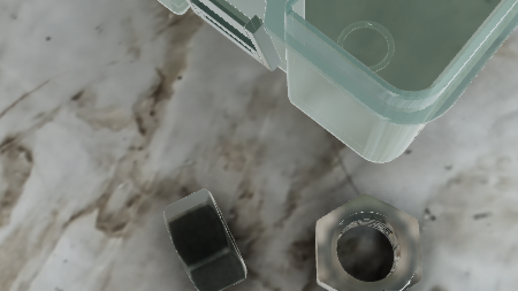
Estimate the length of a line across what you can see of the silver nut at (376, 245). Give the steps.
True size ≈ 2.7 cm
Opposite edges: (317, 281), (417, 221)
Size in the image = √((417 - 317)² + (281 - 221)²) = 117 px
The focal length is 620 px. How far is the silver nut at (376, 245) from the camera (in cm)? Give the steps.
Distance = focal length · true size / size in the image = 620 · 2.7 / 117 = 14.3 cm
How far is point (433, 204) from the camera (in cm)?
15.4
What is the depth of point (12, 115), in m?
0.171
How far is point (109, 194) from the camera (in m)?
0.161
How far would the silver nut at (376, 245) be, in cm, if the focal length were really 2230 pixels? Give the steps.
Distance = focal length · true size / size in the image = 2230 · 2.7 / 117 = 51.5 cm
